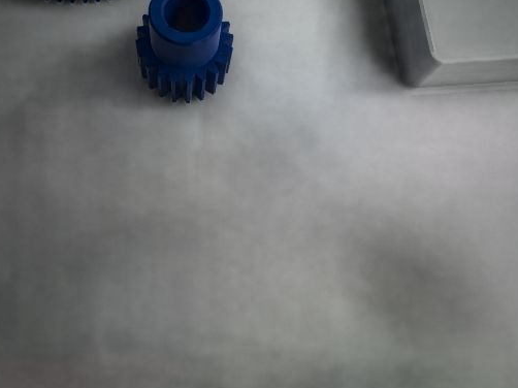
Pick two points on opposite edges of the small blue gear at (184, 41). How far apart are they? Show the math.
True size ~ 2.2 cm
Edges: (135, 41), (233, 41)
Size in the image = 233 - 135 = 98 px
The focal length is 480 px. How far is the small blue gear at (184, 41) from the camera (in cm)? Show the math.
Depth = focal length * true size / size in the image = 480 * 2.2 / 98 = 10.8 cm
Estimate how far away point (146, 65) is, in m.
0.111
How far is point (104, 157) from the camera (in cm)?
11.2
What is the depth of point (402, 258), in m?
0.110
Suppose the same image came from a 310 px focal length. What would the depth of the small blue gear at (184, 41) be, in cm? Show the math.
Depth = focal length * true size / size in the image = 310 * 2.2 / 98 = 7.0 cm
